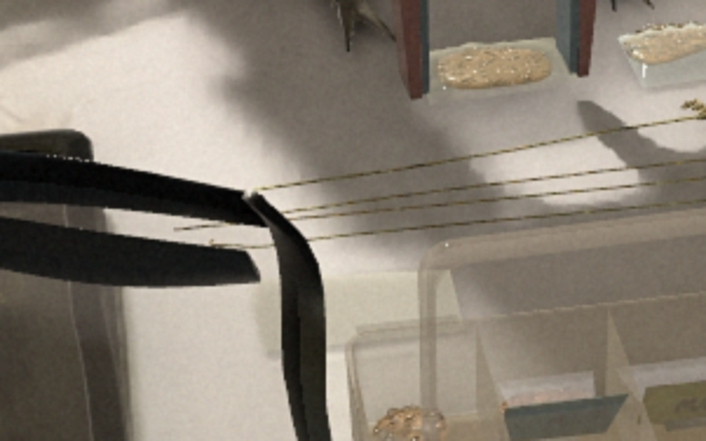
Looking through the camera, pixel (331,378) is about 81.0 centimeters away.
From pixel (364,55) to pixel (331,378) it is 20.1 centimeters.
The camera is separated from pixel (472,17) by 99.4 centimeters.
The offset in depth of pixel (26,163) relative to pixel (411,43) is -34.3 centimeters.
